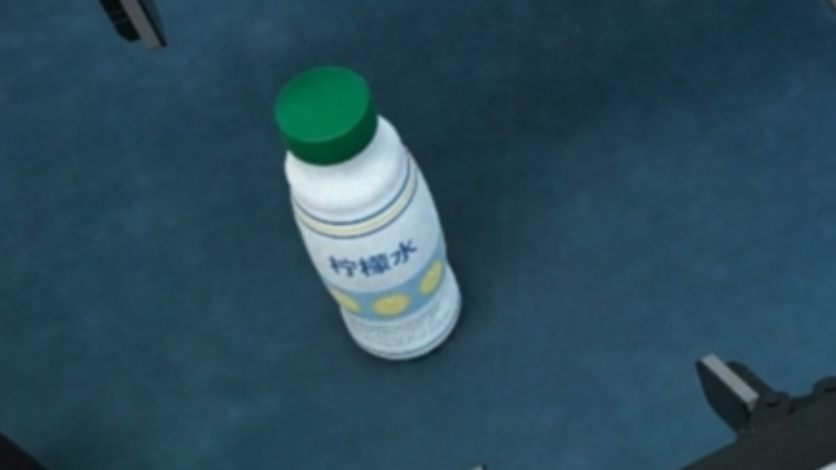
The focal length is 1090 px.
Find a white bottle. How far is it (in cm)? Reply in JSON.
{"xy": [385, 251], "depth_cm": 49.8}
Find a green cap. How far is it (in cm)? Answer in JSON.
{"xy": [318, 113], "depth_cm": 44.8}
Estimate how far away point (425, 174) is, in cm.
66.2
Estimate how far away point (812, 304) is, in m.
0.58
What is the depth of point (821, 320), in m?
0.57
